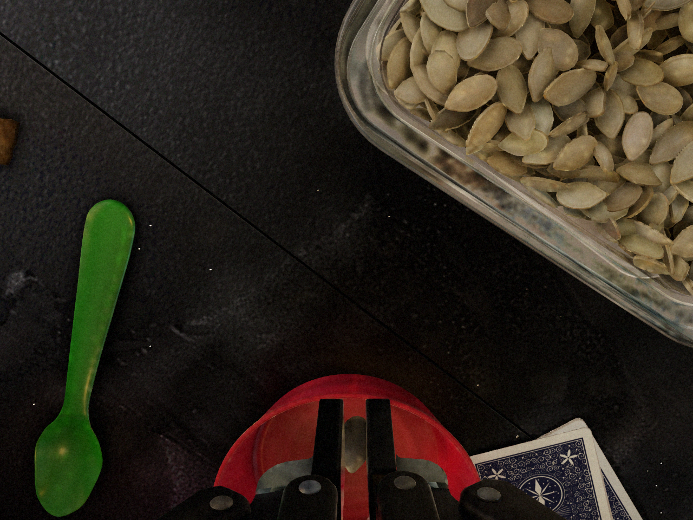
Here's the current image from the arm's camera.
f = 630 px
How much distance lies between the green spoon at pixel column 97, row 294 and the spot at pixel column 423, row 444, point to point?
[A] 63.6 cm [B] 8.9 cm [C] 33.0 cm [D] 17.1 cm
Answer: [D] 17.1 cm
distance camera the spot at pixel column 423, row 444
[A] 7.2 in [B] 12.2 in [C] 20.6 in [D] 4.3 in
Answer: [B] 12.2 in
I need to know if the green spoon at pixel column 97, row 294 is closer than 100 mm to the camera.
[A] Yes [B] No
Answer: [B] No
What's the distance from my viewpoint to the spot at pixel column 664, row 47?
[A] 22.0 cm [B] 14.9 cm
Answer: [A] 22.0 cm
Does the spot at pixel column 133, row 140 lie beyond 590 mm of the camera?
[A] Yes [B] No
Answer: [B] No
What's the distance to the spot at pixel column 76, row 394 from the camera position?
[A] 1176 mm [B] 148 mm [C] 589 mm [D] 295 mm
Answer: [D] 295 mm
